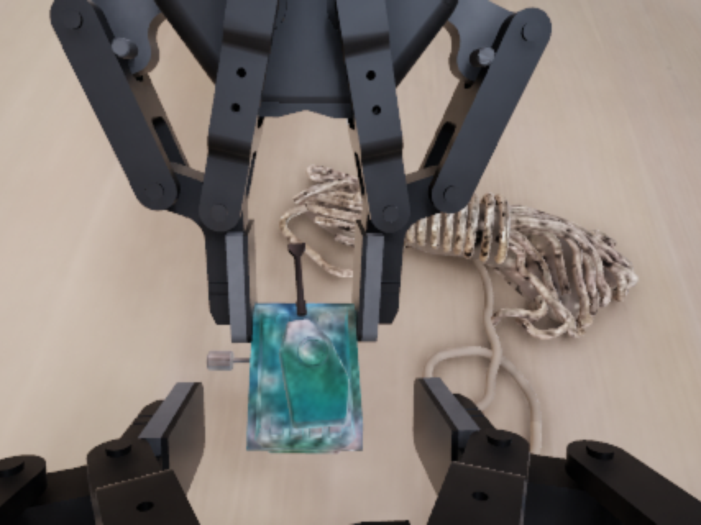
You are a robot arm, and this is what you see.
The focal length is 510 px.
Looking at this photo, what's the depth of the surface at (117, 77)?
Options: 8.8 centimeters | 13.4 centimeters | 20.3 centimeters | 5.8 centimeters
13.4 centimeters

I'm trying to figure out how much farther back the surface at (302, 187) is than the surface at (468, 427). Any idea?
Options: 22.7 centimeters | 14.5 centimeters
22.7 centimeters

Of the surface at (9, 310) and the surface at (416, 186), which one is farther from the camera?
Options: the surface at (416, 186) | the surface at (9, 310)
the surface at (9, 310)

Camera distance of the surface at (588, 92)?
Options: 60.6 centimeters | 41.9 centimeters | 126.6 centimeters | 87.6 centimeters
41.9 centimeters

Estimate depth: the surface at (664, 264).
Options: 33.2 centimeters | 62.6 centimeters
33.2 centimeters

